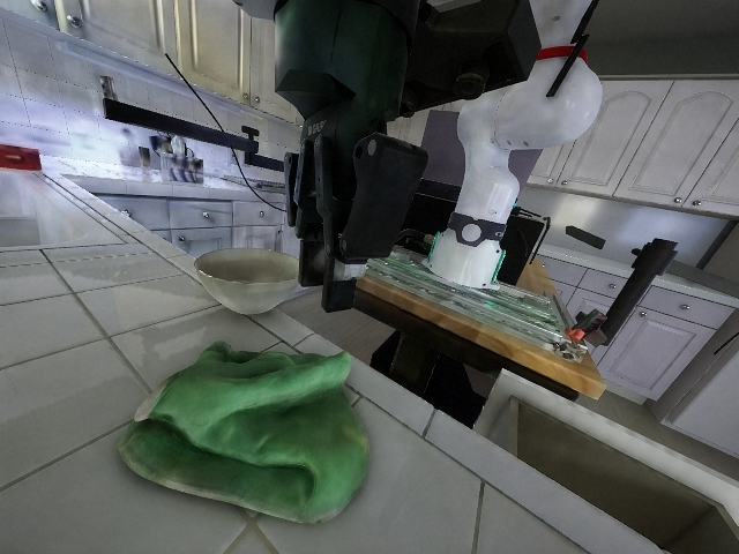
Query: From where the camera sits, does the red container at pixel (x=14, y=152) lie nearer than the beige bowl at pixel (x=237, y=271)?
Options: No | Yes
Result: No
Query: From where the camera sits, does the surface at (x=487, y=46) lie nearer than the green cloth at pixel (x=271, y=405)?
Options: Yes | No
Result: Yes
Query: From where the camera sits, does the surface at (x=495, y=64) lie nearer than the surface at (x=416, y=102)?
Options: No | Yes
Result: Yes
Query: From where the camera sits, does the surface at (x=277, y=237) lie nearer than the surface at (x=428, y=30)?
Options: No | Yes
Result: No
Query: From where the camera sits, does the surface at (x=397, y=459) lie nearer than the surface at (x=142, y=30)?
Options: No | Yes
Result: Yes
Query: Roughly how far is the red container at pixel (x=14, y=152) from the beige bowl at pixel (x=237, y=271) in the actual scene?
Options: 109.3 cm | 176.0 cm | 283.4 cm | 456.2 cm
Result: 109.3 cm
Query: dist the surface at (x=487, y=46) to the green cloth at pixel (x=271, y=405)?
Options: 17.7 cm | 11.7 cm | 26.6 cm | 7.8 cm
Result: 26.6 cm
